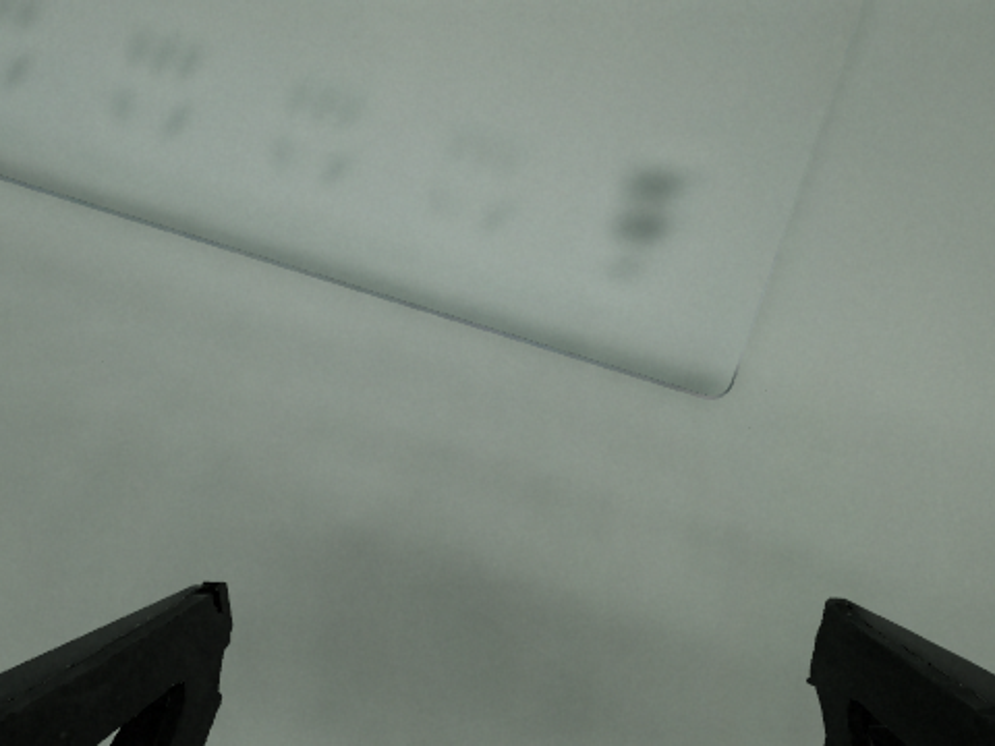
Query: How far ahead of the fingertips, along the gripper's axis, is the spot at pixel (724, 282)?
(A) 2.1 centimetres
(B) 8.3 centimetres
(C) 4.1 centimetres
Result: B
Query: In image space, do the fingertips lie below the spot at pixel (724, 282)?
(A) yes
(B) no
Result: A
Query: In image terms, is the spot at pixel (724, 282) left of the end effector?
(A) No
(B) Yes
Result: A
